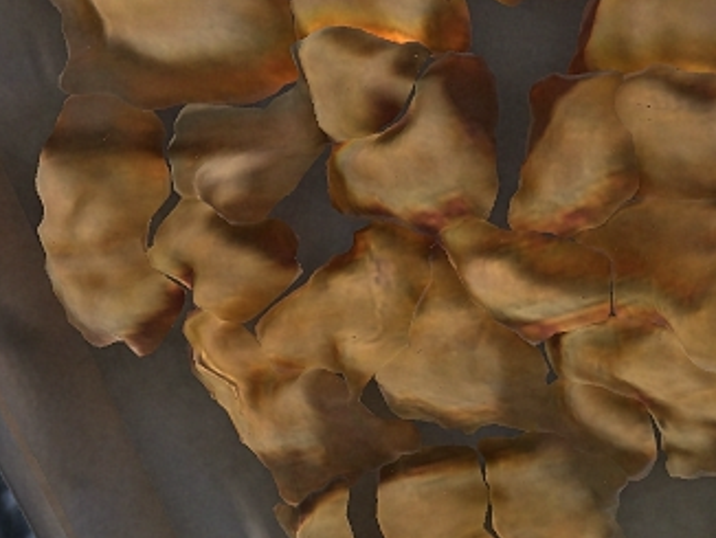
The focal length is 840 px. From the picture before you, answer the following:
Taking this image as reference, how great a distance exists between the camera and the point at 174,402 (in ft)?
0.632

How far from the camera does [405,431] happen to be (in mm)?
182

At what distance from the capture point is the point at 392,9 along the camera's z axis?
171 millimetres

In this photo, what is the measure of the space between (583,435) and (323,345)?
0.202 feet

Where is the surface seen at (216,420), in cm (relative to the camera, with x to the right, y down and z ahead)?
(-3.3, 3.5, 19.3)

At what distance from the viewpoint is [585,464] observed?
186 mm

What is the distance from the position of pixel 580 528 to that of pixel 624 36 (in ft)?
0.357

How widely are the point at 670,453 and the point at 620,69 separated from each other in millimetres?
89

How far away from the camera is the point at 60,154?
0.549ft

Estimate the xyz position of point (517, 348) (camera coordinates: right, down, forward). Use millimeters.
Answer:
(34, 17, 176)

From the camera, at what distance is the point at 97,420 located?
188 millimetres

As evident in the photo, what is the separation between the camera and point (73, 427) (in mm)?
182

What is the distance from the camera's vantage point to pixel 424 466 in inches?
7.31

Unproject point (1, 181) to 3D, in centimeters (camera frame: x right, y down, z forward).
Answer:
(-7.6, -1.8, 18.1)

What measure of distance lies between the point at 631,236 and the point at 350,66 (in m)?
0.065

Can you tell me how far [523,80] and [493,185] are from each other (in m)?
0.026

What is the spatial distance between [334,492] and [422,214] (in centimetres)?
6.2

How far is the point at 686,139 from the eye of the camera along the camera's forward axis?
16.3cm
